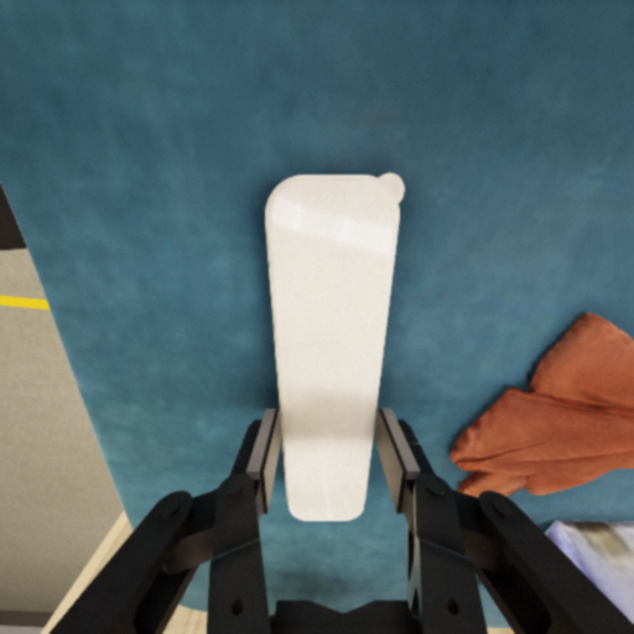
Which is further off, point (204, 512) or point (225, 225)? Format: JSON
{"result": "point (225, 225)"}
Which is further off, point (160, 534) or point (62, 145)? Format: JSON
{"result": "point (62, 145)"}
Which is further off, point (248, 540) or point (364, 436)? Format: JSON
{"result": "point (364, 436)"}
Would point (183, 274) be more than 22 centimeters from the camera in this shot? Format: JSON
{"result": false}
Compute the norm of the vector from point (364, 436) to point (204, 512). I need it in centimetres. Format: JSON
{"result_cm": 7.8}
